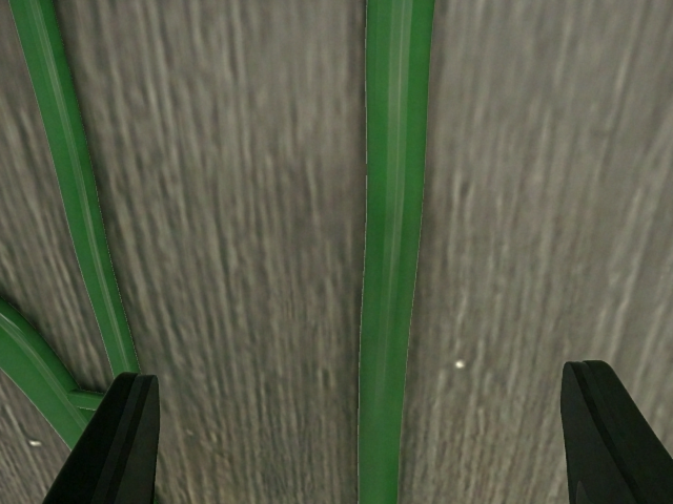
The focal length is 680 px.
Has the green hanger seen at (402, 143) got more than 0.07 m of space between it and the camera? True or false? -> True
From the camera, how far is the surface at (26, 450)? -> Depth: 0.198 m.
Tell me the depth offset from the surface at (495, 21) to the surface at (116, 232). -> My estimate is 0.037 m.
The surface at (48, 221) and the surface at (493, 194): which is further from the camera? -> The surface at (48, 221) is more distant.
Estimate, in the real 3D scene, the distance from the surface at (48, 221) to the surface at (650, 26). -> It comes to 0.121 m.
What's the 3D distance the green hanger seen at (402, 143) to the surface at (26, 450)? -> My estimate is 0.151 m.
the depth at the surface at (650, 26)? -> Somewhere near 0.104 m.
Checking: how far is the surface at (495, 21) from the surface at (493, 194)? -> Looks like 0.032 m.
